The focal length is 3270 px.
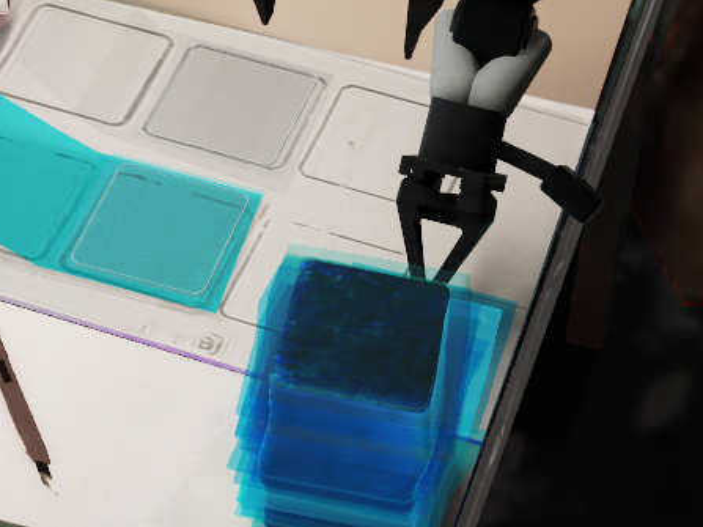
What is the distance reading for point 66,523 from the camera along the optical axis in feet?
7.335

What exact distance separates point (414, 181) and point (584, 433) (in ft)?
3.466

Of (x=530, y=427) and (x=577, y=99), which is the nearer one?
(x=577, y=99)

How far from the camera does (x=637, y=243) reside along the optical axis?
3.556 meters

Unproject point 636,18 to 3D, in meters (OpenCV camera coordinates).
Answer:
(0.233, -0.201, 2.670)

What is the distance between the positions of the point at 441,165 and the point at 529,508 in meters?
1.026

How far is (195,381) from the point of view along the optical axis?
2.339 m

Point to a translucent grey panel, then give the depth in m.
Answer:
(214,96), 2.545 m

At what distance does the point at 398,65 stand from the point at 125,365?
0.399 metres

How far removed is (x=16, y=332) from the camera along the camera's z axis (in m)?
2.362

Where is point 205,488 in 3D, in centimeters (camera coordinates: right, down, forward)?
(-10.1, 15.6, 226.6)

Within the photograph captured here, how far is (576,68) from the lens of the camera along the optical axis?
8.571 ft

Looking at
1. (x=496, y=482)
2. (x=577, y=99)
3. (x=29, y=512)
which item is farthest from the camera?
(x=496, y=482)

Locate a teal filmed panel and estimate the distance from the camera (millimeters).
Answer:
[195, 247], 2422 millimeters

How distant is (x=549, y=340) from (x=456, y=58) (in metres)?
1.133

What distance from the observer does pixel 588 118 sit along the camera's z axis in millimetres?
2568

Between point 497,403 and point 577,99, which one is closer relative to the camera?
point 497,403

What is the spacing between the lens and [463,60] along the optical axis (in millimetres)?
2339

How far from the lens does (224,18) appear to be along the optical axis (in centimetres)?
262.9
